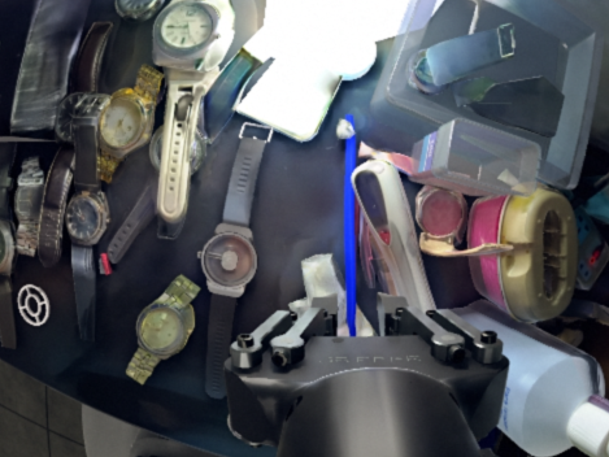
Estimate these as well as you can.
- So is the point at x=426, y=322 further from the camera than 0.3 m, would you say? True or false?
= false
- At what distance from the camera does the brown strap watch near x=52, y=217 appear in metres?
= 0.281
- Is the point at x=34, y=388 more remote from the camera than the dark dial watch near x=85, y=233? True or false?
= true
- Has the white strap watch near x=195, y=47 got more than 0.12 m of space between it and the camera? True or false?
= true
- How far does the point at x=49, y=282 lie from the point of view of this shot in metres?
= 0.309
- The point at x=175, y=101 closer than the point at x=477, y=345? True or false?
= false
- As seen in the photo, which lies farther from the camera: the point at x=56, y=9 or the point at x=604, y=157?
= point at x=604, y=157
